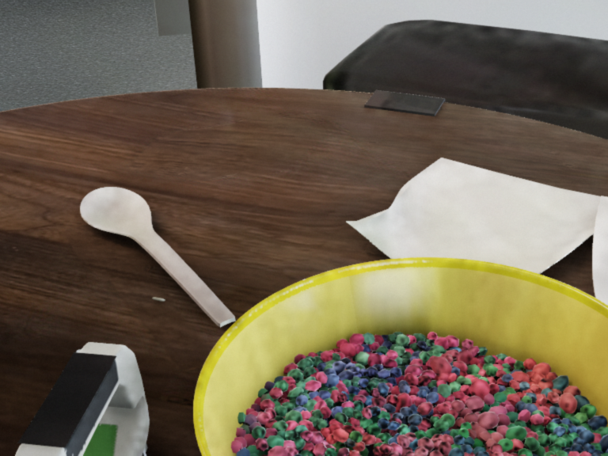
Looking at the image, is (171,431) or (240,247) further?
(240,247)

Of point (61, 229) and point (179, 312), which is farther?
point (61, 229)

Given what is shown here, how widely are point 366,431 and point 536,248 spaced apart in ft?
0.64

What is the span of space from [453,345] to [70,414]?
0.16m

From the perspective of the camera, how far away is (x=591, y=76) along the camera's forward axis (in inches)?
63.52

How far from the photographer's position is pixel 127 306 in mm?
556

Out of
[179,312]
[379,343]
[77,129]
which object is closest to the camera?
[379,343]

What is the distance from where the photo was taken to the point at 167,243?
23.93 inches

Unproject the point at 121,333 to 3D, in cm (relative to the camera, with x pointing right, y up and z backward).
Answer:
(-8.9, -5.2, -53.7)

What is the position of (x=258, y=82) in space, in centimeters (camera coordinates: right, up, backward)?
(-9.3, 29.6, -222.4)

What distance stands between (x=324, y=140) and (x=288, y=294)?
279mm

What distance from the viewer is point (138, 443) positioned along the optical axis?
0.43m

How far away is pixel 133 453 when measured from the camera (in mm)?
422

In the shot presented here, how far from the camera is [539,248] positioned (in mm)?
583

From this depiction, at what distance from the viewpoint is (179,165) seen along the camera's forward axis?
27.12 inches

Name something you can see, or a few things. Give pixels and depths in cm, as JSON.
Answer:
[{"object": "wooden spoon", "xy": [131, 207], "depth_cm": 63.4}, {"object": "small multicoloured pellets", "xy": [271, 406], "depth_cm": 42.3}]

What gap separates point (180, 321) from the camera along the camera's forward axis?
54.3cm

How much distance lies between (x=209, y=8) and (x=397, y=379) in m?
1.83
